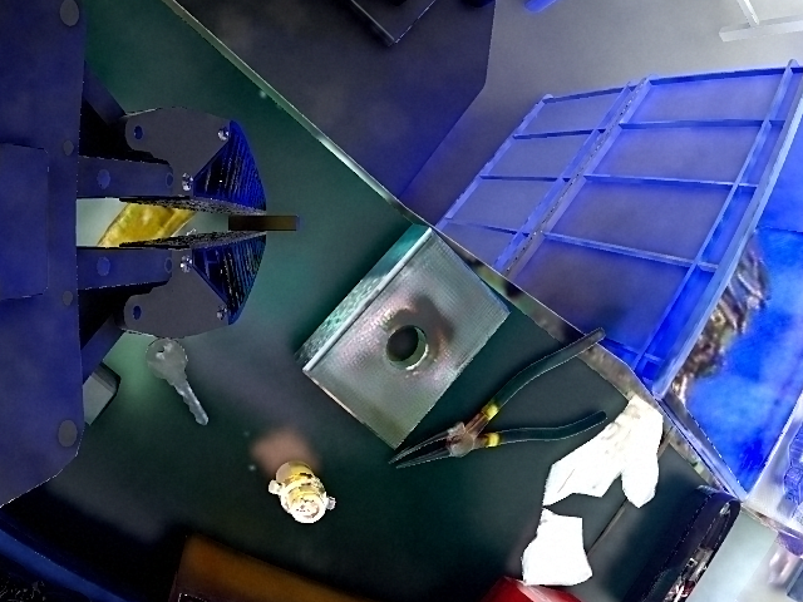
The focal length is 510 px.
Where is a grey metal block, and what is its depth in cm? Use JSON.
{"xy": [388, 325], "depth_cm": 26.7}
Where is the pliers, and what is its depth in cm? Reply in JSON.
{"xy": [466, 439], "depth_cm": 32.1}
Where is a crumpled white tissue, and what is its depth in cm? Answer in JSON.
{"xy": [641, 429], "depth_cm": 40.7}
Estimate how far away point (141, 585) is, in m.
0.23
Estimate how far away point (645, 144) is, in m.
0.79
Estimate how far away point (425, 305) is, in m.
0.28
